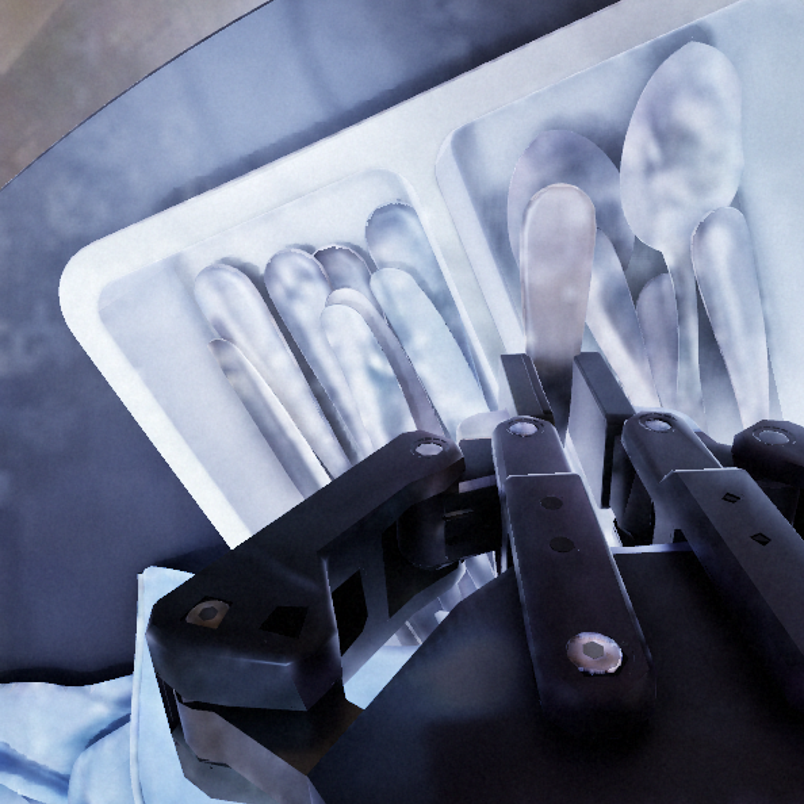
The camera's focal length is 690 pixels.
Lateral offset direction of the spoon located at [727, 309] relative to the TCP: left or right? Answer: Right
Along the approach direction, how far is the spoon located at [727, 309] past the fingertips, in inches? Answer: 1.9 inches
